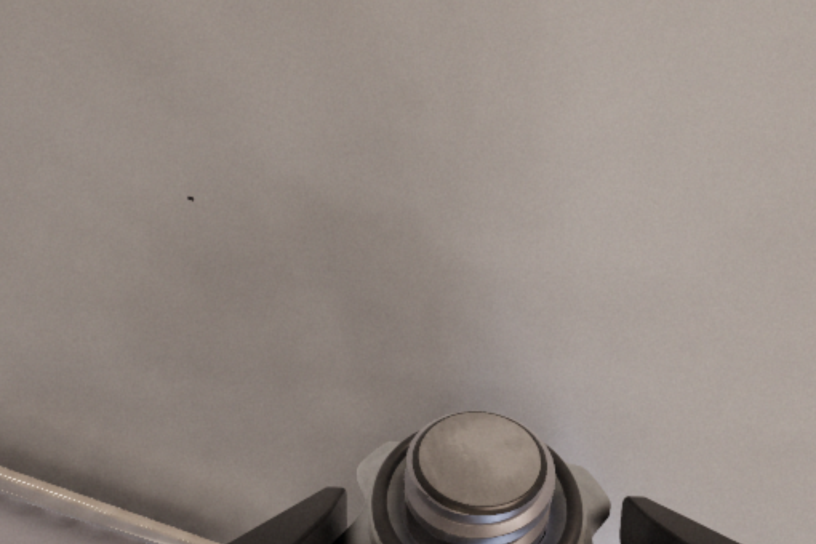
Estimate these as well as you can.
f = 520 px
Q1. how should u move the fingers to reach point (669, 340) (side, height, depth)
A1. right: 5.5 centimetres, up: 2.8 centimetres and forward: 4.6 centimetres

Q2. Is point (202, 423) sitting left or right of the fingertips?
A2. left

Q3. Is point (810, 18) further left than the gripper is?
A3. no

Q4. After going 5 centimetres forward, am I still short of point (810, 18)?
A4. no

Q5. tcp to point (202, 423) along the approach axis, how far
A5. 3.8 centimetres

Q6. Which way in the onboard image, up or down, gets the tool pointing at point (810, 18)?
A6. up

